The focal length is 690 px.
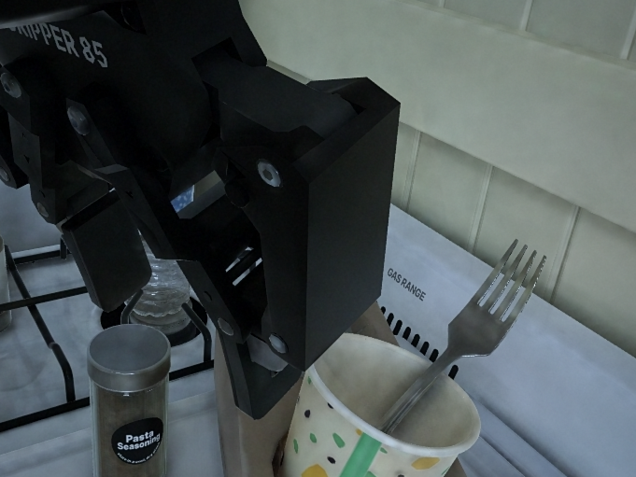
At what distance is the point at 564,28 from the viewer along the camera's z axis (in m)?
0.495

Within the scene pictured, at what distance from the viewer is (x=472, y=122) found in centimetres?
55.4

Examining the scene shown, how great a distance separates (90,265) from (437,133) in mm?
419

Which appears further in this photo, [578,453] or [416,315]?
[416,315]

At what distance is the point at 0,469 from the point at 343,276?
0.351 meters

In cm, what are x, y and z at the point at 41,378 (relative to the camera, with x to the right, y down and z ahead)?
(-23.1, 11.7, 56.9)

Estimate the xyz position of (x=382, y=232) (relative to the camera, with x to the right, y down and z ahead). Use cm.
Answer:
(1.3, -0.1, 14.5)

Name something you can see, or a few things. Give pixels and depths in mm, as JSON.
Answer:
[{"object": "spice jar", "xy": [136, 437], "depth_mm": 371}, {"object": "silver fork", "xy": [483, 331], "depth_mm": 366}]

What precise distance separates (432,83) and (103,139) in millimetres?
474

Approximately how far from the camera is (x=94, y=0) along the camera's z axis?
11.0 centimetres

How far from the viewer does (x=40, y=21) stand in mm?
114

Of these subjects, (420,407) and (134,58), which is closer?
(134,58)

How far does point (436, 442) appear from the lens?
351 millimetres

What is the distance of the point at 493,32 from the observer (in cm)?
52.0

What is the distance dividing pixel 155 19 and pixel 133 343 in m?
0.280

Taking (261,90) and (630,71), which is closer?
(261,90)

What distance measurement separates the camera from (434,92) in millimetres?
578

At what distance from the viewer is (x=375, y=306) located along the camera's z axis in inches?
18.51
